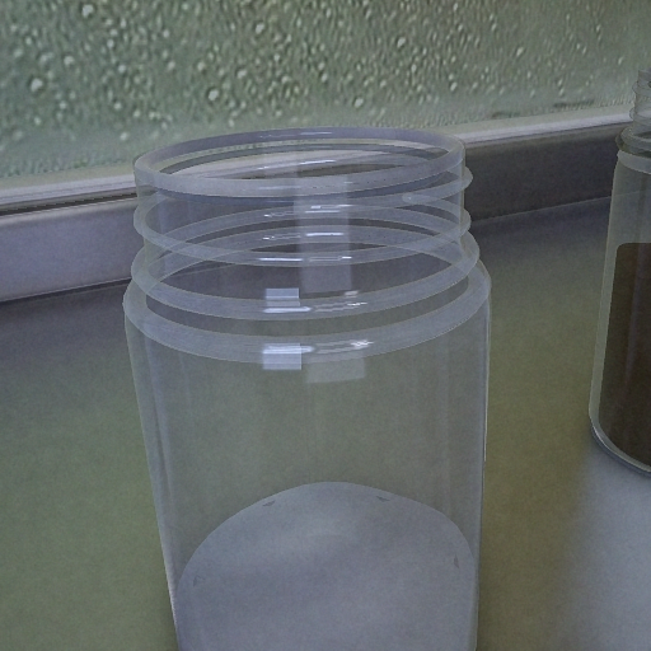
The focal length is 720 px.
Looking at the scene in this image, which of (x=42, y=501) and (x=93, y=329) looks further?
(x=93, y=329)

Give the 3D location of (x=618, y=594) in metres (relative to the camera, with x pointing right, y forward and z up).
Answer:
(0.058, 0.142, -0.053)

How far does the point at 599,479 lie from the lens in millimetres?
177

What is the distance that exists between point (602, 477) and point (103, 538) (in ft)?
0.397

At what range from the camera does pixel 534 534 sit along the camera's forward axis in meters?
0.159

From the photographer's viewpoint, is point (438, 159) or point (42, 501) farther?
point (42, 501)

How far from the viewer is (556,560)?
0.498 feet

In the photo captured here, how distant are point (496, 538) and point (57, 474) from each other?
0.373 ft

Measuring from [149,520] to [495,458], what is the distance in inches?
3.50

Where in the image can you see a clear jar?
(301, 492)

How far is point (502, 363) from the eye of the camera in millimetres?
240

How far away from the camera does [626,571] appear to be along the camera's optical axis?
5.81 inches

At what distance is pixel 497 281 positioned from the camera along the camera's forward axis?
0.314 m

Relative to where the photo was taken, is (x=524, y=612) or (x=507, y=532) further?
(x=507, y=532)

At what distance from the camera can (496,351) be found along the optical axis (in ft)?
0.814

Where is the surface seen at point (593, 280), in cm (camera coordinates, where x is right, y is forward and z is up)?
(11.6, 31.0, 2.0)

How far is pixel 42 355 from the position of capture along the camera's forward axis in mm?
263

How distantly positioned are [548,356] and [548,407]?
0.036m
